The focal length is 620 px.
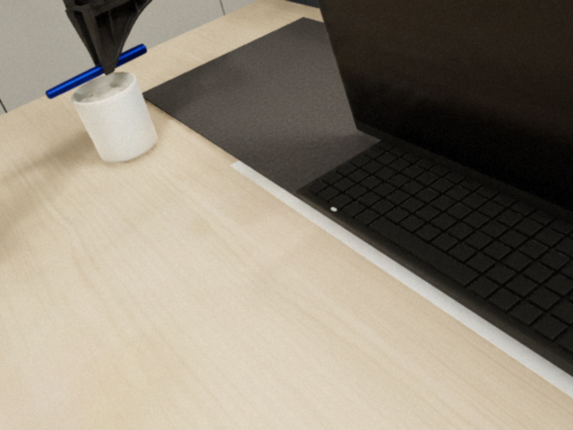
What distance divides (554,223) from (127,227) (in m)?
0.425

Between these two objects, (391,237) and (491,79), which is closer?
(491,79)

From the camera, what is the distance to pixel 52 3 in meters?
2.100

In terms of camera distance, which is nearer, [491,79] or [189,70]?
[491,79]

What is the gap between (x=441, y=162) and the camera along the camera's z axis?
0.590 meters

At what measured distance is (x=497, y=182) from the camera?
0.539 meters

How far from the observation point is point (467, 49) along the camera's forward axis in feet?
1.526

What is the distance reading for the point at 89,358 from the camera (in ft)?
1.718

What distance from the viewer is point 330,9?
22.82 inches

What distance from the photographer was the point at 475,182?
567mm

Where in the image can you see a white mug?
(107, 120)

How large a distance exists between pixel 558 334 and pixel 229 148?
44.8 centimetres

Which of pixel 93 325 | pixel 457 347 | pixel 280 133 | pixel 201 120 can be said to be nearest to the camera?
pixel 457 347

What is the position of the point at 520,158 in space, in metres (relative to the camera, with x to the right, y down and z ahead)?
(0.188, -0.046, 0.493)

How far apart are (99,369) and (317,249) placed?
0.214 m

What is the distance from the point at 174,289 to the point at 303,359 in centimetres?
15.9

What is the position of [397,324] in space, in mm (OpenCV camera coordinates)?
(86, 85, 478)

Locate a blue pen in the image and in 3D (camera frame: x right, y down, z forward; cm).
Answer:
(77, 80), at (-24.7, -15.9, 73.3)

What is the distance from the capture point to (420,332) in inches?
18.38
